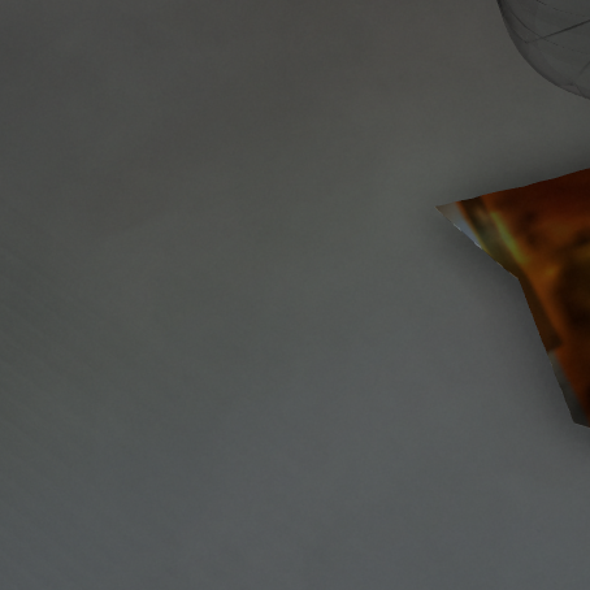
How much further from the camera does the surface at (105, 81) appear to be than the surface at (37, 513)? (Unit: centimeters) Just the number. 6.3
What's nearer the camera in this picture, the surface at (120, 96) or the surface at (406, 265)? surface at (406, 265)
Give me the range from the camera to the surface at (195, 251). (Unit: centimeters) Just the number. 22.5
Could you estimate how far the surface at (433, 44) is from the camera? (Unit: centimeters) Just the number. 23.7
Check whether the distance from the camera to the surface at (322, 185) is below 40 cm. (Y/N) Y.
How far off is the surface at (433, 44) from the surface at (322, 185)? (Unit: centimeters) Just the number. 4.5
